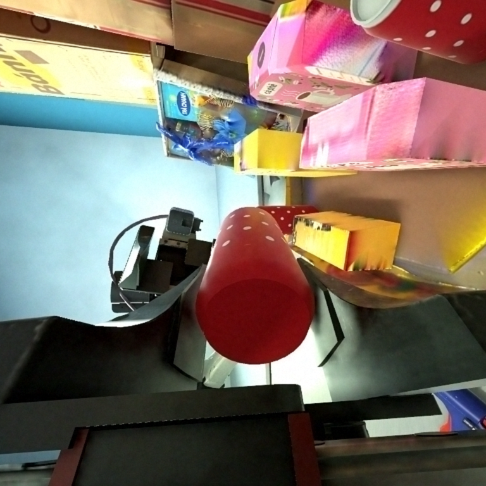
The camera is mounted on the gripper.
Is the pink box at pixel x=431, y=109 left or right of the gripper, and by how much? Reply in plain English. -> Should be 11.6 cm to the right.
how far ahead along the gripper direction is the pink box at pixel x=431, y=109
Reply in plain English. -> About 6.0 cm, forward only.
